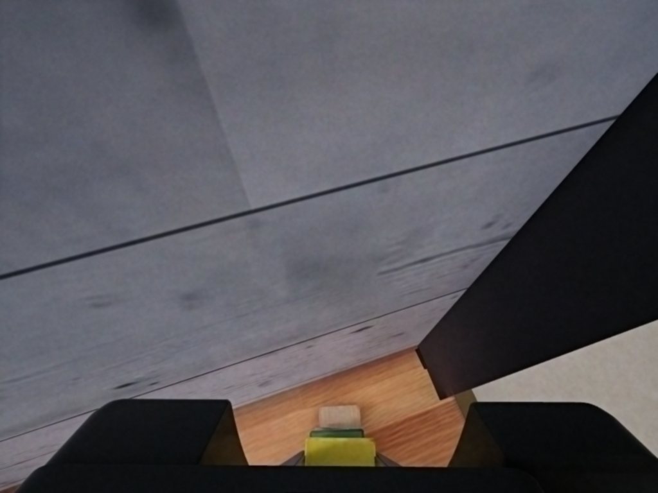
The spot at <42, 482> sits 35 mm from the camera.
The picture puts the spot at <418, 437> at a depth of 242 mm.
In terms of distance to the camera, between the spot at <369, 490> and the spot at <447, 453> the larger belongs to the spot at <447, 453>.
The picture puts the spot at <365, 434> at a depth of 243 mm.
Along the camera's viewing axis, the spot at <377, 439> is 241 mm out.
